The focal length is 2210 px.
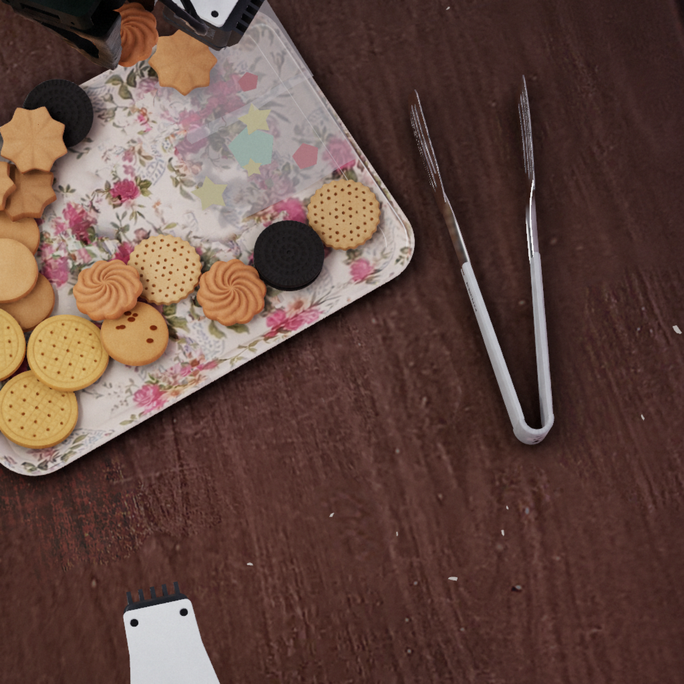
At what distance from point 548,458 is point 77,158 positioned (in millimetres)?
359

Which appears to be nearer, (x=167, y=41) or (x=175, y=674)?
(x=175, y=674)

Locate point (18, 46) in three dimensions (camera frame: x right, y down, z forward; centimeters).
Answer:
(-21.4, -19.5, 145.7)

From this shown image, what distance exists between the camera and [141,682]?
1.12 metres

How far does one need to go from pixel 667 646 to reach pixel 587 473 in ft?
0.39

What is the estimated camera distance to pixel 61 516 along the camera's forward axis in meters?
1.36

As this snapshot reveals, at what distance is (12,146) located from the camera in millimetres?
1406

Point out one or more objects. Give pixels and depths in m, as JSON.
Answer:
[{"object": "flower cookie", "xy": [23, 136], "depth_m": 1.407}, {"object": "small swirl cookie", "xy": [238, 288], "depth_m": 1.398}, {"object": "clear plastic packet", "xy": [218, 164], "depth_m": 1.435}, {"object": "tan cookie", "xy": [349, 201], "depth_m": 1.423}, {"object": "brown swirl cookie", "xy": [115, 280], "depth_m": 1.386}]

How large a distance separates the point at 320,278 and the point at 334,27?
0.594ft

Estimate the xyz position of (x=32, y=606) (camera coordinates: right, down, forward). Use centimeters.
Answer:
(-18.8, 16.1, 133.8)

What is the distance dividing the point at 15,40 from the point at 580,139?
0.38 m

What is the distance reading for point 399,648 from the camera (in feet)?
4.41

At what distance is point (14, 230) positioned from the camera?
1.40m

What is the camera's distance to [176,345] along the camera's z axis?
1.39m

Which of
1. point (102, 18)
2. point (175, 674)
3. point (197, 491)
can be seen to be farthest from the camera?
point (197, 491)

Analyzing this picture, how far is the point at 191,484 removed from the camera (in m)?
1.37

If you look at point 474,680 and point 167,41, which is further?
point 167,41

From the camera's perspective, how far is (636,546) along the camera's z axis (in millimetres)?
1375
